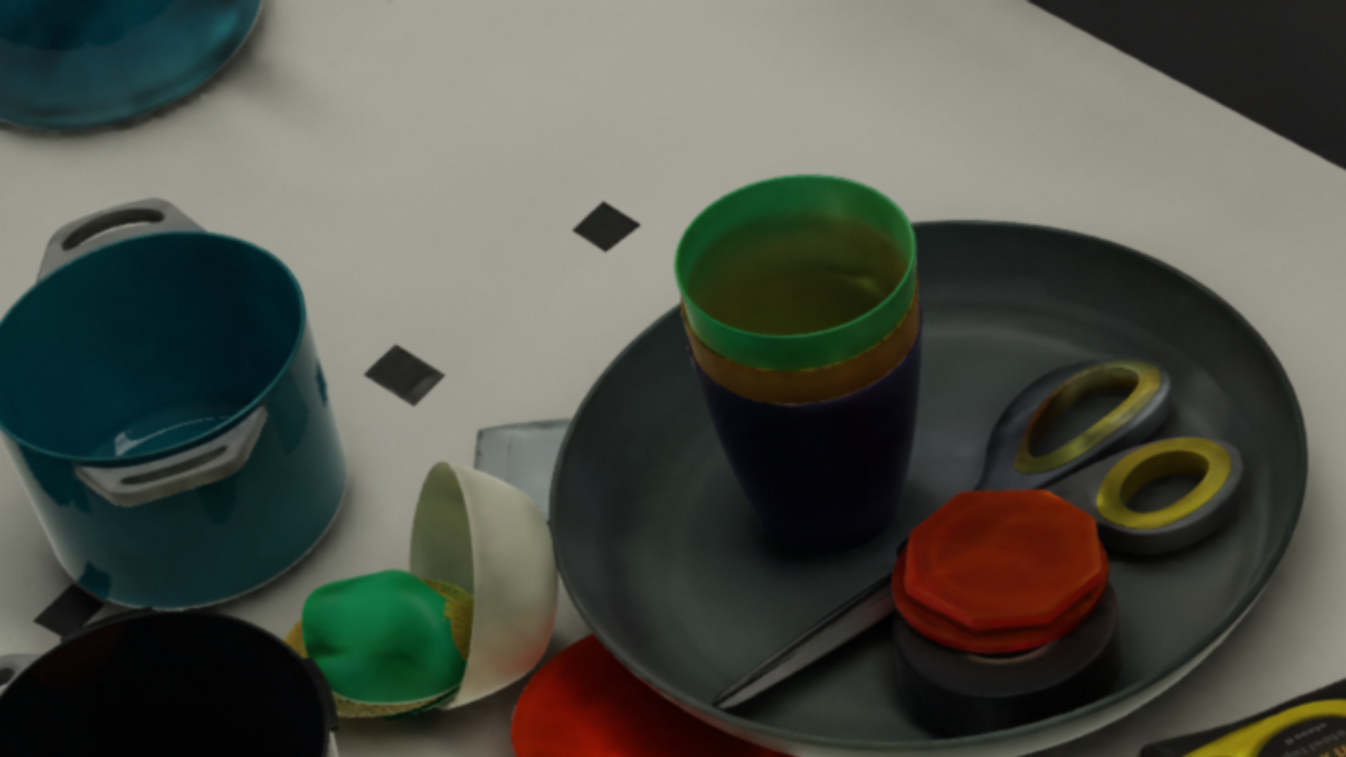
From this photo, how wide is the green cup at (821,252)?
Answer: That'd be about 0.08 meters.
what depth is the green cup at (821,252) at
Answer: The camera is 1.55 meters from the green cup at (821,252).
The teal pot at (144,490) — how wide is it in reality?
Answer: About 0.11 meters, judging by the image.
